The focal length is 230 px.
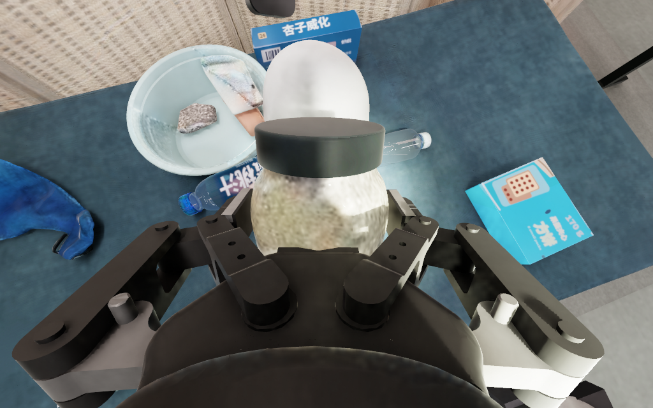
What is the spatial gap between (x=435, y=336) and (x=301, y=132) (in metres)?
0.08

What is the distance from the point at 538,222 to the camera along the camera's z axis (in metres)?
0.42

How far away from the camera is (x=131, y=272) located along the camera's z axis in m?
0.07

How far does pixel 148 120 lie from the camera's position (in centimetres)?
43.0

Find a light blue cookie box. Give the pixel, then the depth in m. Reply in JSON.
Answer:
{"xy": [529, 229], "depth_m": 0.415}

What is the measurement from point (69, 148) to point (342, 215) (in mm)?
673

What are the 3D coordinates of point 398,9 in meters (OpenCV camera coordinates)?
(0.192, -0.522, 0.622)

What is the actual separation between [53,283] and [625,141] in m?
1.21

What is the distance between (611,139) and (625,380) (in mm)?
1373

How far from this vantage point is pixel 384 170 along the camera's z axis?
0.49 meters

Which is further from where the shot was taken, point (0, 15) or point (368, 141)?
point (0, 15)

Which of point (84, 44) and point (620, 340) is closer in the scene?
point (84, 44)

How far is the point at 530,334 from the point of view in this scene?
6.1 centimetres

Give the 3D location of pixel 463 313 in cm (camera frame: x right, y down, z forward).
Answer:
(25.3, 20.3, 42.9)

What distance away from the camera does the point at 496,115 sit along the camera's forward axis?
52.7 cm

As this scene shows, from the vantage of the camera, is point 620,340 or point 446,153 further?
point 620,340

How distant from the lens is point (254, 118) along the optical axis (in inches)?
17.97

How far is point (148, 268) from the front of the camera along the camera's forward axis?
8.0 cm
